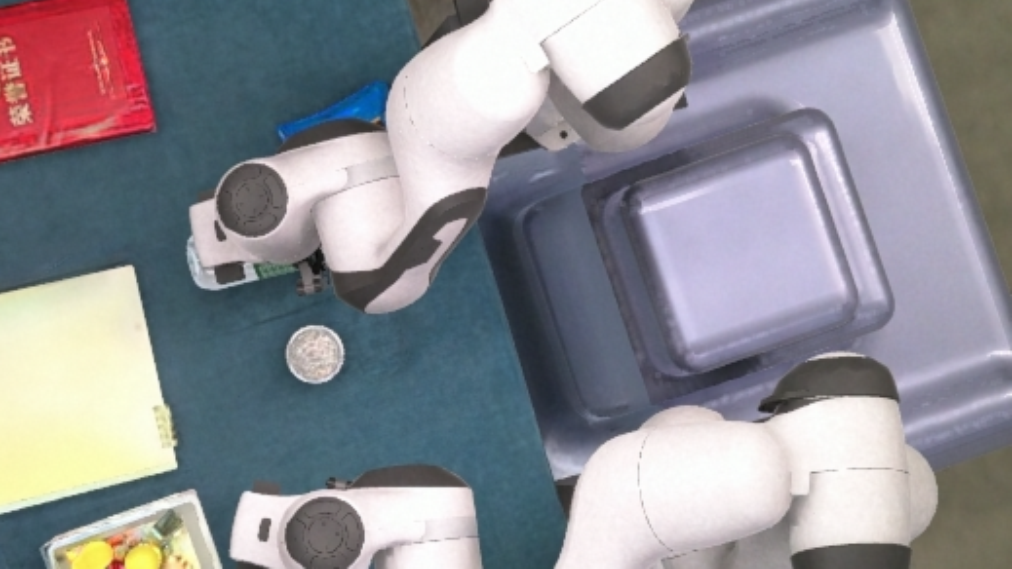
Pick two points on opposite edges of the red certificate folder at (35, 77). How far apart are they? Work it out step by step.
True size ≈ 15.4 cm
Opposite edges: (20, 3), (50, 151)
Size in the image = √((50 - 20)² + (151 - 3)²) = 151 px
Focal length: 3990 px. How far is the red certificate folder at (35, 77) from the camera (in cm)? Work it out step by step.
Distance = focal length · true size / size in the image = 3990 · 15.4 / 151 = 406.9 cm
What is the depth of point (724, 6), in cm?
447.6
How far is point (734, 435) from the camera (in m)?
3.378
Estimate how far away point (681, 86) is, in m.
3.416
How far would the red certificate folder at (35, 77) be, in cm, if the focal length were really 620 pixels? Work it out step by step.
Distance = focal length · true size / size in the image = 620 · 15.4 / 151 = 63.2 cm
